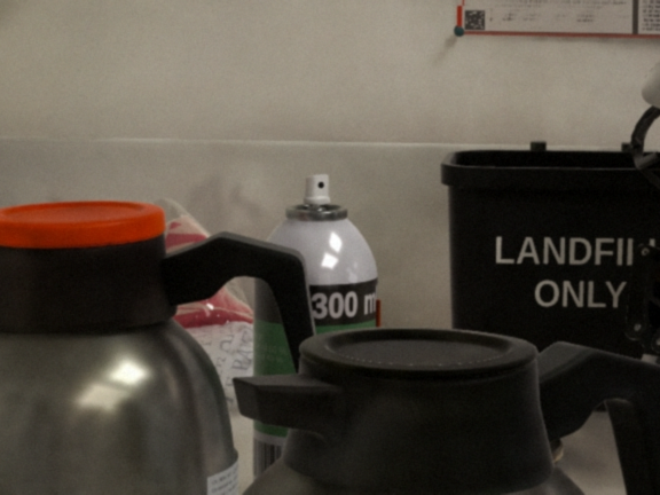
The range from the camera to point [295, 268] is 1.22 meters.
Point [336, 101] has a depth from the camera of 1.91 meters.
From the lens, point [102, 254] is about 1.20 meters away.
Looking through the camera, point [643, 123] is about 1.61 meters away.
In camera coordinates, point [437, 8] has a depth of 1.89 meters.
Seen from the camera, point [179, 425] lies at a depth of 1.20 meters.
Between point [179, 425] and point [102, 254], the distance is 0.09 meters.
A string stretched from point [336, 101] to point [84, 75] would measure 0.20 meters.
